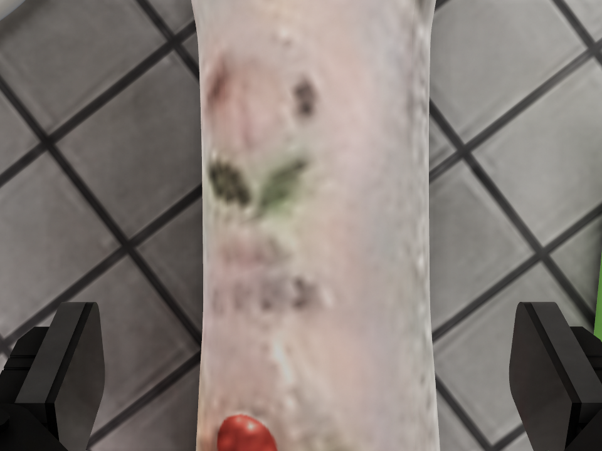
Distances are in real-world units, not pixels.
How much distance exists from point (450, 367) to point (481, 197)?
0.167 ft

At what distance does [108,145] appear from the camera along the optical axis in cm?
26.1

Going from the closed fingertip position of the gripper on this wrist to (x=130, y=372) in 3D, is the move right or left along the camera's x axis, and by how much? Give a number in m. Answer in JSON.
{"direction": "left", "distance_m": 0.052}

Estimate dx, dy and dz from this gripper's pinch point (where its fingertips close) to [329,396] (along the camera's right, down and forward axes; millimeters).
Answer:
(5, 18, 12)

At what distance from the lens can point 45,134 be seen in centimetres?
26.0

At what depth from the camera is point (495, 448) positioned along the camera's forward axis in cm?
26.7

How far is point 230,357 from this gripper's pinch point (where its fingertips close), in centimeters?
2.9

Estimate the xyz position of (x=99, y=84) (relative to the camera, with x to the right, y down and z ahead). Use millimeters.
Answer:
(-59, -41, 260)

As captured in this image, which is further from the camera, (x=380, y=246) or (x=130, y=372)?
(x=130, y=372)

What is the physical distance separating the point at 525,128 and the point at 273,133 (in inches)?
3.66

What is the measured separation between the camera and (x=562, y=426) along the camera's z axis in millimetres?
154

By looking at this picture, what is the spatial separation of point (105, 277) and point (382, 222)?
96mm

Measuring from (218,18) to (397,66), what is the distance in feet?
0.143

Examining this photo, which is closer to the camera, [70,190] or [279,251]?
[279,251]

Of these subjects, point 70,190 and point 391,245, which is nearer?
point 391,245

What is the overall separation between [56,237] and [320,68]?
0.344 feet

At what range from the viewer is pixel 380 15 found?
20.4cm

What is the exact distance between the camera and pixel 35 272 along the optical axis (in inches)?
10.32

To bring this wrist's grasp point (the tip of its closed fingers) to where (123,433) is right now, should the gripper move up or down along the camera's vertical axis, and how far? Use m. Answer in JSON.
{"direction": "down", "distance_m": 0.040}

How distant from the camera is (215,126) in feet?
0.704

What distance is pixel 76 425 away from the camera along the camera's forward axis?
0.162 metres

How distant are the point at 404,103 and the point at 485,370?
9.5 centimetres

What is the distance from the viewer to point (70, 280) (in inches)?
10.33

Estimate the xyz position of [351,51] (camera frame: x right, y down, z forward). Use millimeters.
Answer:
(11, -39, 202)

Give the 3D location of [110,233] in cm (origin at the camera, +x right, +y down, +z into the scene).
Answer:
(-5.6, 0.2, 26.2)
